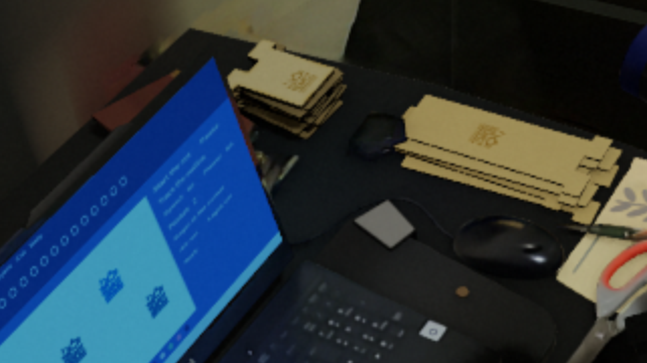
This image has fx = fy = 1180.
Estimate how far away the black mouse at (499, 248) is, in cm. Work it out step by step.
Physical size ≈ 10.6 cm
Edges: (453, 248), (561, 248)
Size in the image = 561 - 453 = 108 px
Depth = focal length · physical size / size in the image = 1180 · 10.6 / 108 = 115.8 cm
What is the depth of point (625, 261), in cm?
115.7
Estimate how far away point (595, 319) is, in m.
1.13
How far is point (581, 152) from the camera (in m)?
1.25
